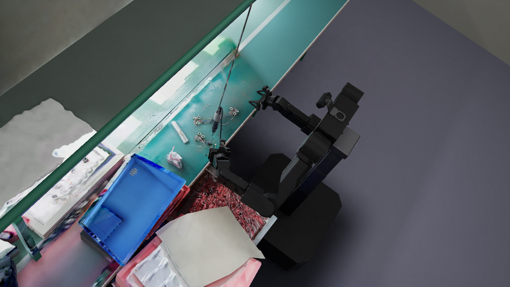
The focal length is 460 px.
Tell me the distance from the viewpoint to the blue plastic bin at x=115, y=227. Use cm. 206
Please, the length of the blue plastic bin at x=115, y=227, in cm? 43
How wide is the blue plastic bin at x=115, y=227 from the gripper's point of view, in cm? 28
